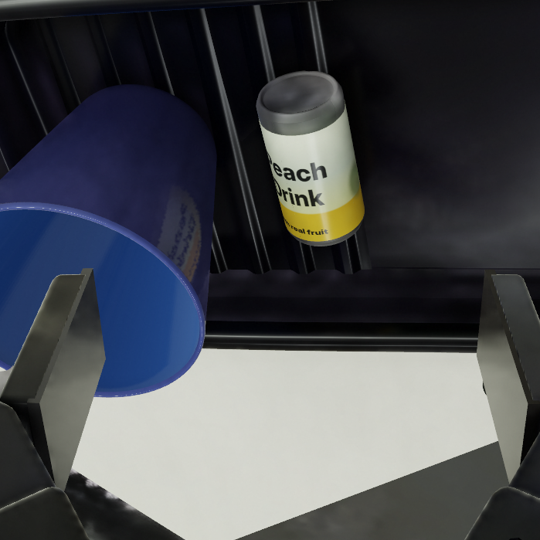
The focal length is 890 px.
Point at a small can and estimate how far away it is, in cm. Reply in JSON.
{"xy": [307, 97], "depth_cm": 27.4}
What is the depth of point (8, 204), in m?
0.230
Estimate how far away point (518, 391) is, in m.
0.140
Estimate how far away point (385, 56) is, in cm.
27.9
